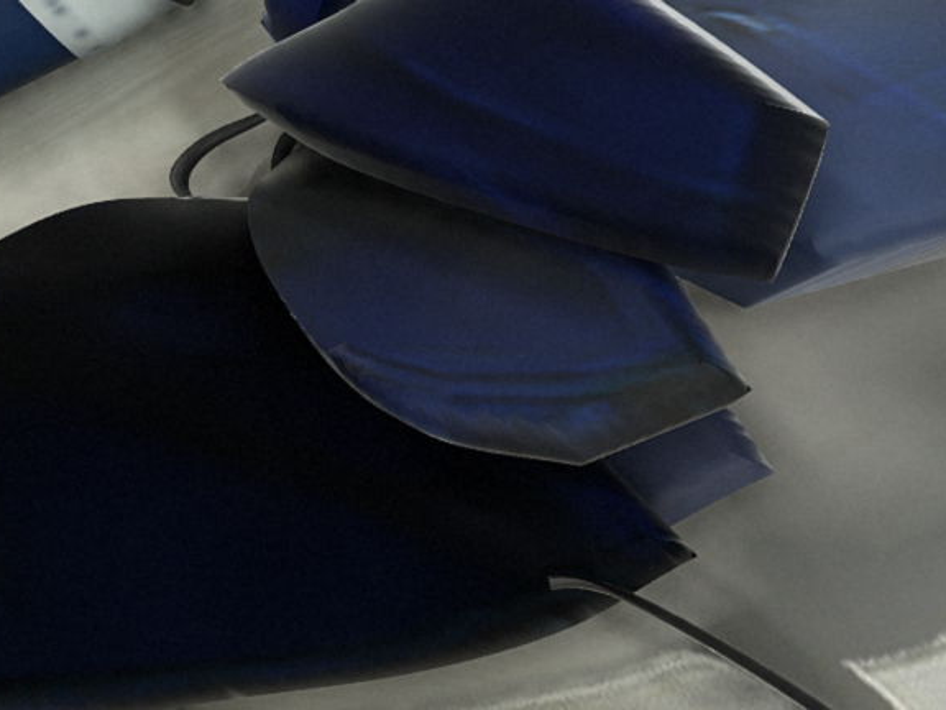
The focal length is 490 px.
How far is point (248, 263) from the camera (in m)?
0.106
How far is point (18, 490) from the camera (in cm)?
8.7
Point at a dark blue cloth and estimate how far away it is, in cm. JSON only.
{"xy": [564, 91], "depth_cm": 7.7}
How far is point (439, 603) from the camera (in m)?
0.087
